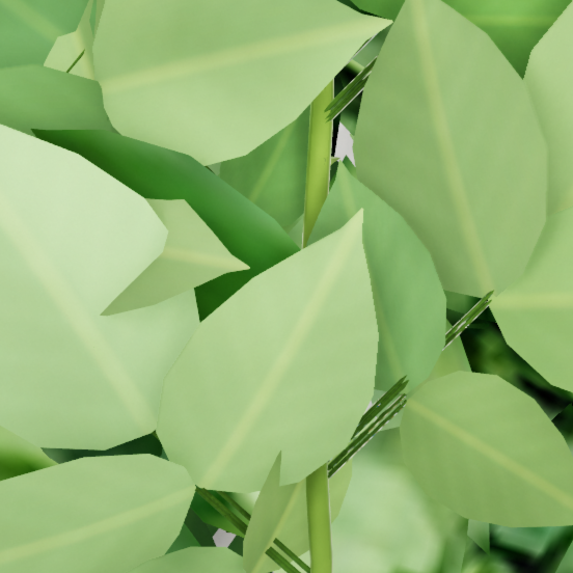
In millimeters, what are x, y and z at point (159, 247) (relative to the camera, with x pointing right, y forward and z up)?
(-19, 103, 6)

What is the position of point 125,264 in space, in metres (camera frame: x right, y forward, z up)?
(-0.024, 0.102, 0.004)

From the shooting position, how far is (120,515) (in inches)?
4.14

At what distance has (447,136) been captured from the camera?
0.103 meters

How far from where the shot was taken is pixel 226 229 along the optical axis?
10.4 centimetres

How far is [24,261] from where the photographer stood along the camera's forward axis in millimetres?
97

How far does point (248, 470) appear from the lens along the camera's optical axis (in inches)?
4.36

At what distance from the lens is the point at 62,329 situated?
100 millimetres

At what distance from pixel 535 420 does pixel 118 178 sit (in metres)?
0.072

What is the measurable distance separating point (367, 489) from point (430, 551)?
0.023m

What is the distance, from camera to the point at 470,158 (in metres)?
0.101

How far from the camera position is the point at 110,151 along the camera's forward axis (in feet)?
0.335

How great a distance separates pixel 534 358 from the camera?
0.326ft

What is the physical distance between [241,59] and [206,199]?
0.069ft

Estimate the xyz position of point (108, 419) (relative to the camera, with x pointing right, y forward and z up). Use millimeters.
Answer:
(-26, 105, -20)

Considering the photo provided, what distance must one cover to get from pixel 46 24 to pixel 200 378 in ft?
0.208

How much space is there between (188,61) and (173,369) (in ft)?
0.147
